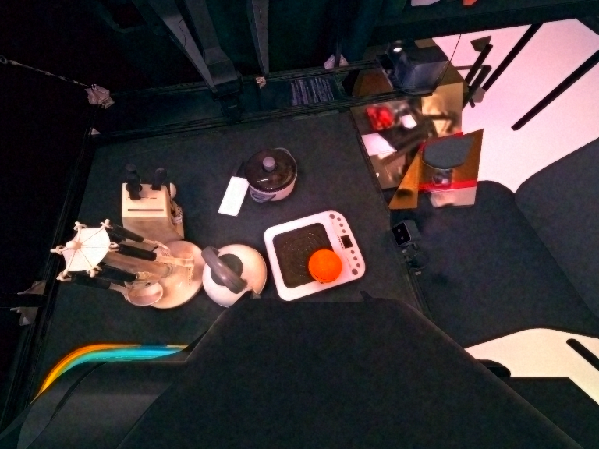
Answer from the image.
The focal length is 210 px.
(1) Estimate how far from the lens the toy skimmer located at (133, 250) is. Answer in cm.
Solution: I'd estimate 28.0 centimeters.
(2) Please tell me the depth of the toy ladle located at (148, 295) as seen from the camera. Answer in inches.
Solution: 15.5 inches from the camera.
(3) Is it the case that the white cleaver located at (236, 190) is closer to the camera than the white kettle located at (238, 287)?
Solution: No.
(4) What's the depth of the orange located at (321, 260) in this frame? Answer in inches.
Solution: I'd say 14.0 inches.
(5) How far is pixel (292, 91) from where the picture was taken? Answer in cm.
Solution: Maybe 66.0 centimeters.
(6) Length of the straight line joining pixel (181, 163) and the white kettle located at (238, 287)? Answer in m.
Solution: Roughly 0.412 meters in a straight line.
